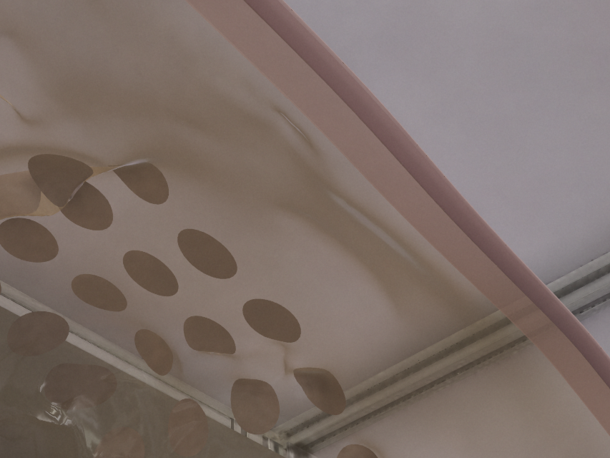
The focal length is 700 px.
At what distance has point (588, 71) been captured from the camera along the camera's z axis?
467mm

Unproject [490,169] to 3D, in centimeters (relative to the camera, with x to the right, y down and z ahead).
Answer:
(13.7, -4.4, 51.8)

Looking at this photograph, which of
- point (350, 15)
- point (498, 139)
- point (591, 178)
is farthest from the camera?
point (591, 178)

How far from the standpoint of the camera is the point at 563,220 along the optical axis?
560mm

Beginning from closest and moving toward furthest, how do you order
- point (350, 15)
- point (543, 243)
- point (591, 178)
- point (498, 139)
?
point (350, 15), point (498, 139), point (591, 178), point (543, 243)

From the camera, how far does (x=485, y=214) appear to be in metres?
0.548

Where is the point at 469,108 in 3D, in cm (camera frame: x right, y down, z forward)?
(11.3, -8.3, 47.9)

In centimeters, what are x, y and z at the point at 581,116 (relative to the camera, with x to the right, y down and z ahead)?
(19.4, -7.9, 49.1)

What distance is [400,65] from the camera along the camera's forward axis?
451 mm

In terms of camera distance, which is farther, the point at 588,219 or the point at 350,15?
the point at 588,219

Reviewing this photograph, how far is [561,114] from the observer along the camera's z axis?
0.489 m

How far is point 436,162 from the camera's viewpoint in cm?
50.8

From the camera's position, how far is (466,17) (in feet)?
1.418

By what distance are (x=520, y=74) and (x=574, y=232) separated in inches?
6.66

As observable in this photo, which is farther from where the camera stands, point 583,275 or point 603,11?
point 583,275

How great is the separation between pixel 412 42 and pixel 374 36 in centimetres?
2.5

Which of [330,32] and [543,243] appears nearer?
[330,32]

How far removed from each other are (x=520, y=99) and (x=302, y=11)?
16.4cm

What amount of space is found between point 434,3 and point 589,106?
0.145 m

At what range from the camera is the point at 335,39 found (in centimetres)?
43.5

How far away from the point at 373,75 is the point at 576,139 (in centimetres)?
16.3

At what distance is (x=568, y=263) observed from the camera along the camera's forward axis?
0.596 m

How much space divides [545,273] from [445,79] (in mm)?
228
